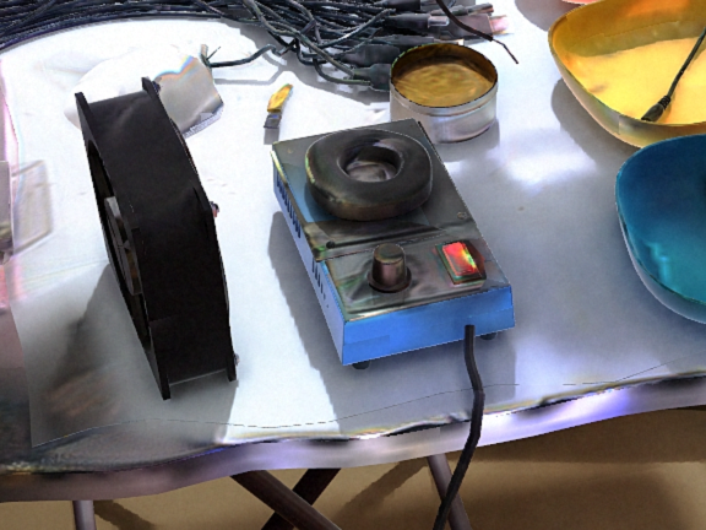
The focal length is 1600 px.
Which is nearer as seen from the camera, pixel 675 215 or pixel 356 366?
pixel 356 366

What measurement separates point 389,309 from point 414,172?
0.093m

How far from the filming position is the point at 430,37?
1.030 m

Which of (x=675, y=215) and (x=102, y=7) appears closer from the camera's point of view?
(x=675, y=215)

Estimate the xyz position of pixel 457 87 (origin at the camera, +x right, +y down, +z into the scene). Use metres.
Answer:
(0.065, -0.109, 0.992)

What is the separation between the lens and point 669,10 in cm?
104.6

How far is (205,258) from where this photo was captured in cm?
76.8

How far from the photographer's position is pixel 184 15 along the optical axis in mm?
1085

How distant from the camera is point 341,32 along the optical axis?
3.459ft

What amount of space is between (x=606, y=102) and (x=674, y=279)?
164 mm

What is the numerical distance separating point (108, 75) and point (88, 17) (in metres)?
0.102

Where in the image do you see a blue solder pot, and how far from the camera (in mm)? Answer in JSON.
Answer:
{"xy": [390, 231], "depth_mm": 851}

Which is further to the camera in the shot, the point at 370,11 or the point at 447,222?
the point at 370,11

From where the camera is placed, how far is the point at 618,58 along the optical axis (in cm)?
103.0

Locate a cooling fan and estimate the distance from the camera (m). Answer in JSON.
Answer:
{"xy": [172, 249], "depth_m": 0.759}

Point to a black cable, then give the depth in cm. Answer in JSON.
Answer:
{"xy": [471, 339], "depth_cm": 81.4}

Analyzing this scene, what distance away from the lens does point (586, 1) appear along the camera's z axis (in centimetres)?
106.9

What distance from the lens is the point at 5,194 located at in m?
0.933

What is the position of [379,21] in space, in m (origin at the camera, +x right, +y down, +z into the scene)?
(0.017, -0.158, 1.045)

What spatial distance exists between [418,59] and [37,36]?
262 millimetres

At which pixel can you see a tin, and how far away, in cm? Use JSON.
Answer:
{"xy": [432, 92], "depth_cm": 99.1}
